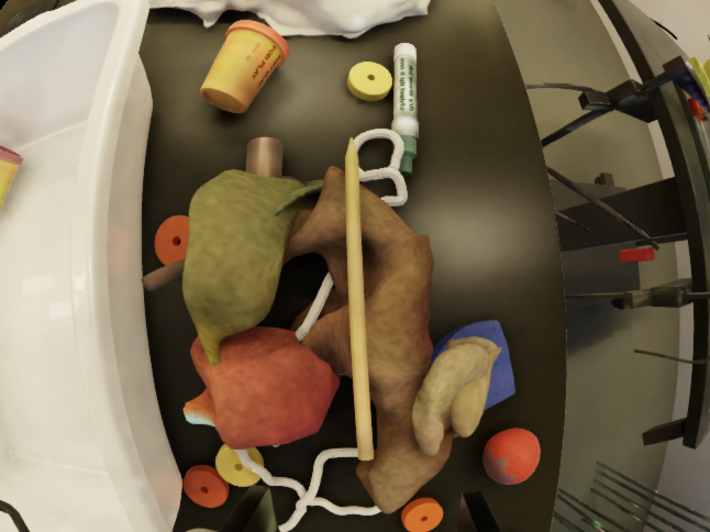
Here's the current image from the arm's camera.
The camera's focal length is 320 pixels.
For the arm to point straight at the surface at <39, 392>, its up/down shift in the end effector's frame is 0.010 m down.
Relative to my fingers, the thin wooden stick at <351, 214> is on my left.
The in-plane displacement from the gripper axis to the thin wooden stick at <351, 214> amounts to 0.010 m to the left and 0.118 m up.
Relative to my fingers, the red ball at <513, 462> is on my right.
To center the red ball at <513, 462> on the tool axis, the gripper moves 0.105 m to the right and 0.053 m down.
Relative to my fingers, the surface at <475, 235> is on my right.
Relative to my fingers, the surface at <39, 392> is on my left.
